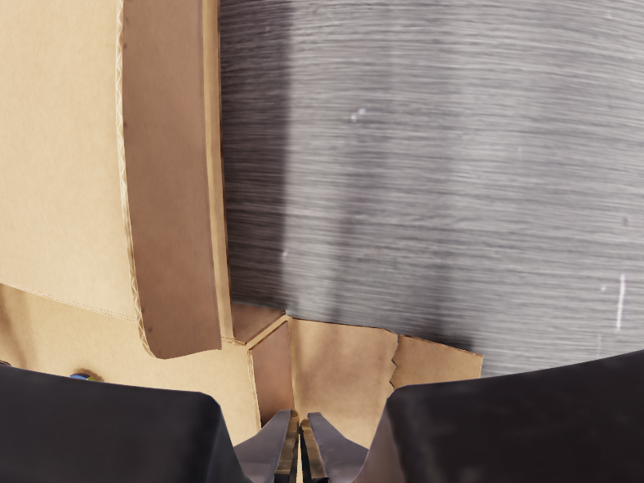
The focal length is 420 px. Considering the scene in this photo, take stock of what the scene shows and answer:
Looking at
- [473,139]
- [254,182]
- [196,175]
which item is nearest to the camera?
[196,175]

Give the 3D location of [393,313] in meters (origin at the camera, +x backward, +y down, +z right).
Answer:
(-0.124, 0.022, 0.021)

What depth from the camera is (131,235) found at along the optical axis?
2.59 inches

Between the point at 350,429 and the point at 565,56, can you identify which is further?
the point at 350,429

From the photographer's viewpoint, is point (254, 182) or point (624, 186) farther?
point (254, 182)

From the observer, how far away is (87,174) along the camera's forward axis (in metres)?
0.107

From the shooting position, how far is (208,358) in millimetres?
146

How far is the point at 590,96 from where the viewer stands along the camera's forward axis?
9.6 cm

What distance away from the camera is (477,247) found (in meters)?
0.113

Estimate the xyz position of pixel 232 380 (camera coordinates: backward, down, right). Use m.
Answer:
(-0.144, 0.051, -0.032)

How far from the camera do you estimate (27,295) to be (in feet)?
0.573

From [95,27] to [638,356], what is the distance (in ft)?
0.423

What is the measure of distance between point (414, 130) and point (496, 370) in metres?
0.076

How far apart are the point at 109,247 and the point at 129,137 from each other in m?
0.060

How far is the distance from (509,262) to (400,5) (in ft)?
0.264

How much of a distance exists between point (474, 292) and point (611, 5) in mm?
96

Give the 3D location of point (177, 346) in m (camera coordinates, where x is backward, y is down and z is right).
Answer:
(-0.082, 0.022, -0.030)

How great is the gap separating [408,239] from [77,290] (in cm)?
10.6

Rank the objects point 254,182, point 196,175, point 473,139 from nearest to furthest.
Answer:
1. point 196,175
2. point 473,139
3. point 254,182

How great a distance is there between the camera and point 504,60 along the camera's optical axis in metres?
0.102

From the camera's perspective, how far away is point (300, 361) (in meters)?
0.134

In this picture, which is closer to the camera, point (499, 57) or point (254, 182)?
point (499, 57)

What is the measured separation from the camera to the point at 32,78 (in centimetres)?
10.5
